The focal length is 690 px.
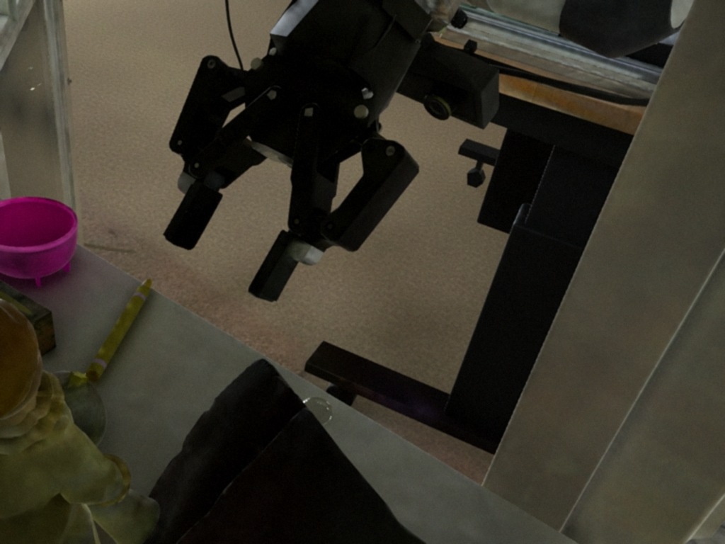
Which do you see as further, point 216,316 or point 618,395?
point 216,316

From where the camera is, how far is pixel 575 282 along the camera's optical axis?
0.942 ft

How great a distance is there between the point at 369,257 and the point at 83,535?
150.7 cm

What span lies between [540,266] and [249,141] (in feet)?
2.184

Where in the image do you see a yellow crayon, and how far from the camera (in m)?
[131, 308], 0.420 m

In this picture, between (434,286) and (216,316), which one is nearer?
(216,316)

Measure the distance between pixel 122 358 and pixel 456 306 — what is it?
4.198 feet

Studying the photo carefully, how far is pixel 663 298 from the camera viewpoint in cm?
27.0

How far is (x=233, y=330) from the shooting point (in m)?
1.433

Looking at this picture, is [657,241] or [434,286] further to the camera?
[434,286]

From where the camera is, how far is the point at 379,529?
20.0 cm

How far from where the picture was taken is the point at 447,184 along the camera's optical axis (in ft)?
6.897

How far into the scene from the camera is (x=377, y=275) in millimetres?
1669

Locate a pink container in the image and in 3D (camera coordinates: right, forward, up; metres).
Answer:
[38,253], at (-0.194, 0.413, 0.011)

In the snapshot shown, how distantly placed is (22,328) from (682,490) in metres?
0.287

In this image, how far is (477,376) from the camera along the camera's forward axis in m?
1.125

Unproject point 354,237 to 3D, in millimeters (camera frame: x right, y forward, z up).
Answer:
(-4, 353, 18)

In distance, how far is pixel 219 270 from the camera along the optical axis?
62.40 inches

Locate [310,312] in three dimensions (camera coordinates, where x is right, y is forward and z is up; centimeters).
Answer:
(-11.4, 152.1, -8.8)
